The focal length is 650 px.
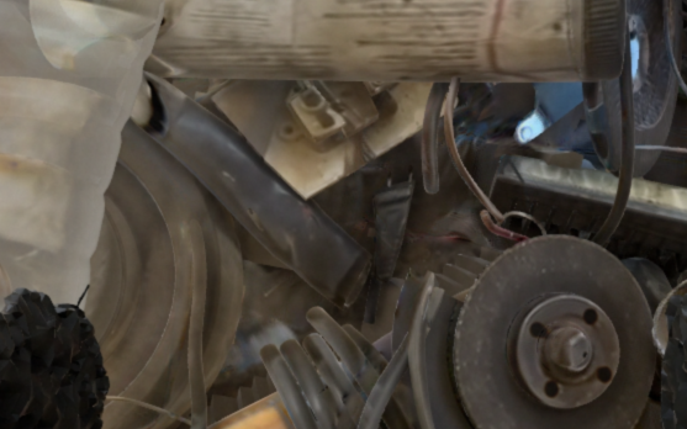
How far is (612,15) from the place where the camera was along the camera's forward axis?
0.672 ft

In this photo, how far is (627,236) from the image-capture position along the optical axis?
302 mm

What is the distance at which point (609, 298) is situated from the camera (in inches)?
9.81

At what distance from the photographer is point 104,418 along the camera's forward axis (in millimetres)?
273

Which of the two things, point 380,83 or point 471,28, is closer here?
point 471,28

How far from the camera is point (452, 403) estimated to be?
9.20 inches

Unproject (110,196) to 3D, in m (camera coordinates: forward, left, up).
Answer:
(0.303, 0.108, 0.008)

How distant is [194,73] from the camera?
285mm

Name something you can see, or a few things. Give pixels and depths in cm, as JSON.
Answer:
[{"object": "dark grey tube", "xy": [174, 128], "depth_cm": 28.0}]

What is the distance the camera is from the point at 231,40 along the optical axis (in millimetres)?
261

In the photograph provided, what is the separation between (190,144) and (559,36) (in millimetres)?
155

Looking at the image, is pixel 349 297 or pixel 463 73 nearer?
pixel 463 73

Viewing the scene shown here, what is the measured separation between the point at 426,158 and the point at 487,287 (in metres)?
0.054

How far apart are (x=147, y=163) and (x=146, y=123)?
19 mm

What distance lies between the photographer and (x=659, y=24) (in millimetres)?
318

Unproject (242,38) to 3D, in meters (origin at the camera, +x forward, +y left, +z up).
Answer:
(0.260, 0.040, 0.070)

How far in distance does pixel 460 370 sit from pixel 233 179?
0.415 feet

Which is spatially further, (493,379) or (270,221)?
(270,221)
